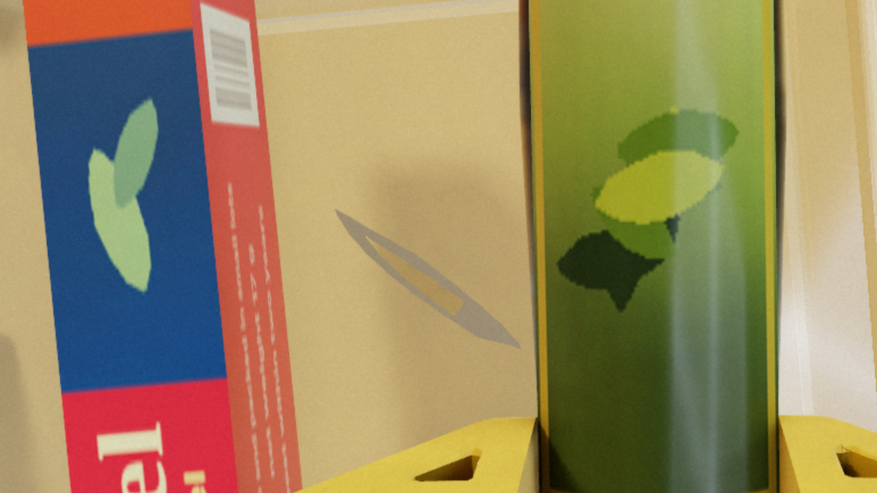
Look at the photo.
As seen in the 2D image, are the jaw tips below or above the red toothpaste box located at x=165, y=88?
below

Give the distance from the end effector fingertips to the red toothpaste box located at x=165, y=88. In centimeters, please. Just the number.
6.9

